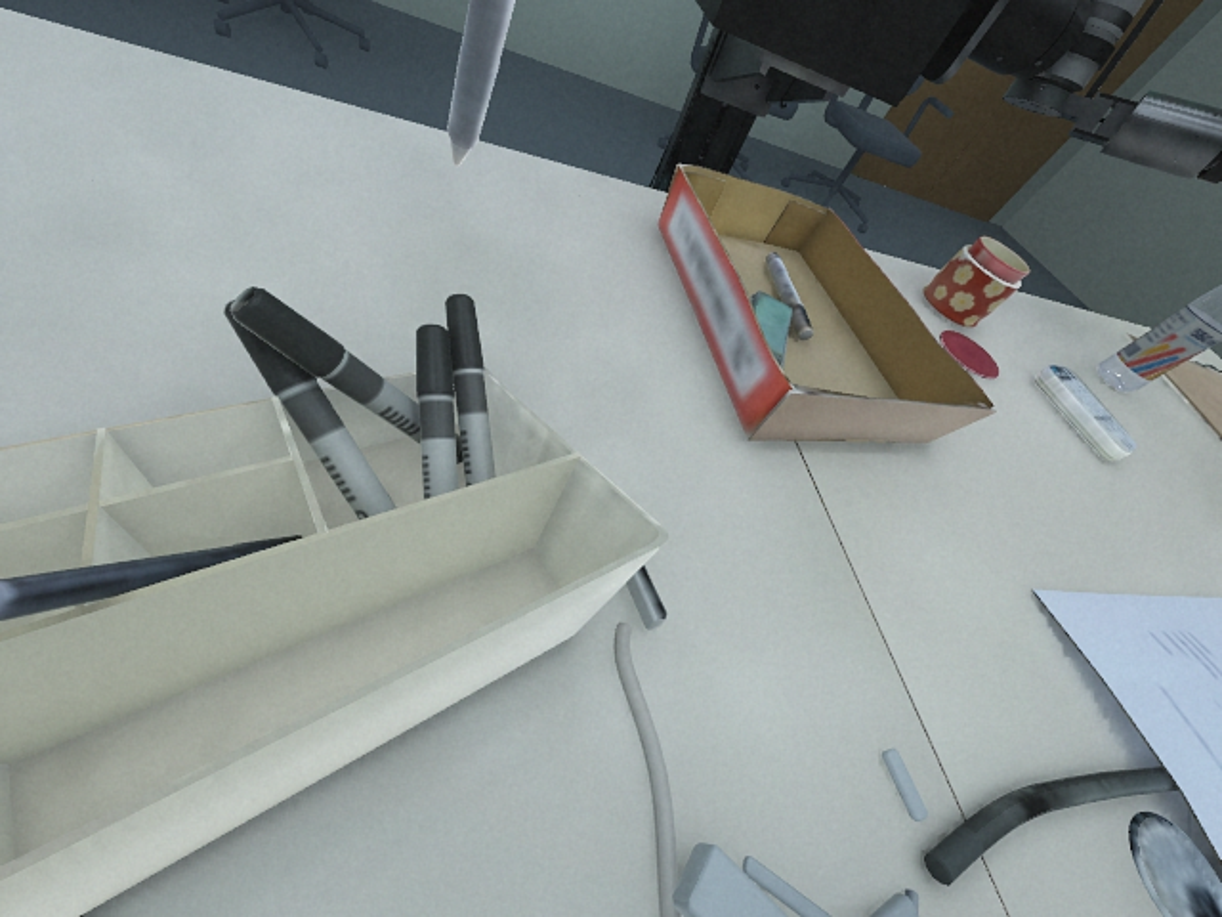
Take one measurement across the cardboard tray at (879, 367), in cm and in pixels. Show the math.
Real span ≈ 35.3 cm
Edges: (671, 181), (887, 441)
Span in pixels = √((887 − 671)² + (441 − 181)²) = 338 px
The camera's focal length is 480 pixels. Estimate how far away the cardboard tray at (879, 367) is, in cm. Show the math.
Distance = focal length × real span / span in pixels = 480 × 35.3 / 338 = 50.1 cm
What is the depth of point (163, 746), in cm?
19.0
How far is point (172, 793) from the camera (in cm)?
10.1
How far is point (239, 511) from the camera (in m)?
0.20
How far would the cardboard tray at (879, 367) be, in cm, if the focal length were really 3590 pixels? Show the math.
Distance = focal length × real span / span in pixels = 3590 × 35.3 / 338 = 374.9 cm
